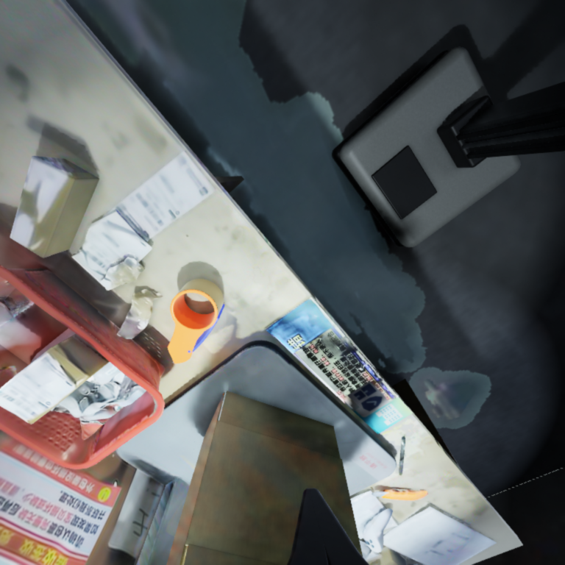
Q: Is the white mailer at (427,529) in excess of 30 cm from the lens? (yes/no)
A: yes
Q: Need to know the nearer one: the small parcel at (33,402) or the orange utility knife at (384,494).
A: the small parcel
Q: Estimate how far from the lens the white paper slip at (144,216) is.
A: 46 cm
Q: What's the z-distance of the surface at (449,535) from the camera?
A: 79 cm
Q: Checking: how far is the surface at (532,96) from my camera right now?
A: 64 cm
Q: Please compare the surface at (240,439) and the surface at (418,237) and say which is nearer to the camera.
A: the surface at (240,439)
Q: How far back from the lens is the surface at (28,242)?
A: 42 cm
